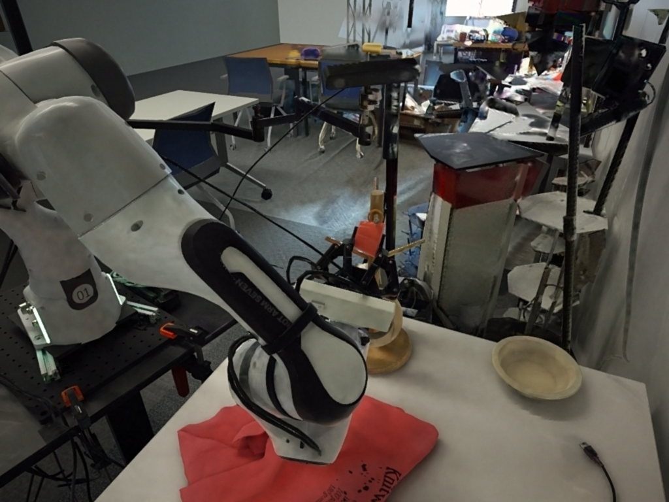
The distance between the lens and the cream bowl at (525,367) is 34 inches.
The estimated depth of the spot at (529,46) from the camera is 83 inches.
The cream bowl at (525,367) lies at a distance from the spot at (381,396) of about 12 inches.
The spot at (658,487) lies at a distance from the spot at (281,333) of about 26 inches.
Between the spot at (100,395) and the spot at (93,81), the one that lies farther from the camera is the spot at (100,395).
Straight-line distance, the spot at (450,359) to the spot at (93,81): 30 inches.
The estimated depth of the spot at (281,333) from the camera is 17 inches.
